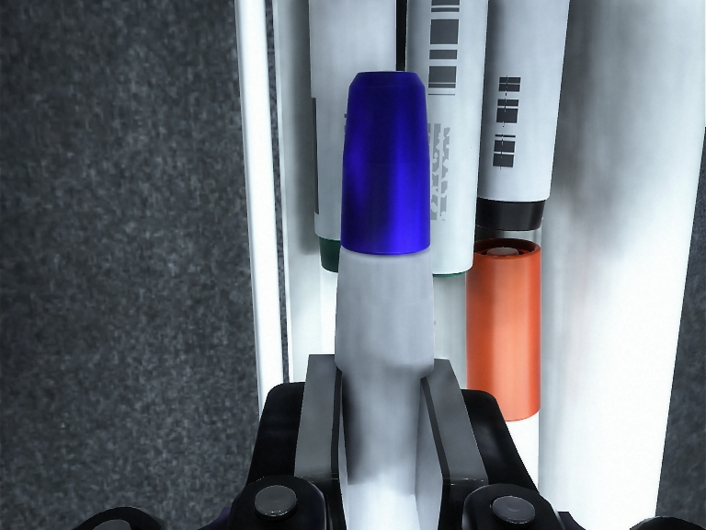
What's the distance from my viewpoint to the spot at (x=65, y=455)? 94.0 cm
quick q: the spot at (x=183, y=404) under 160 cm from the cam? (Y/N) Y
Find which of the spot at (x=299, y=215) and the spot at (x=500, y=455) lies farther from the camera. The spot at (x=299, y=215)
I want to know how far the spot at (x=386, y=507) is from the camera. 11.5 cm
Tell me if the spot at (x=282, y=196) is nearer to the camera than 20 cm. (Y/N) Y
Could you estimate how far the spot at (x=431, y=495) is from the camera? 9.7 cm
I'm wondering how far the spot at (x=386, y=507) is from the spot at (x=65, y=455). 95.4 cm
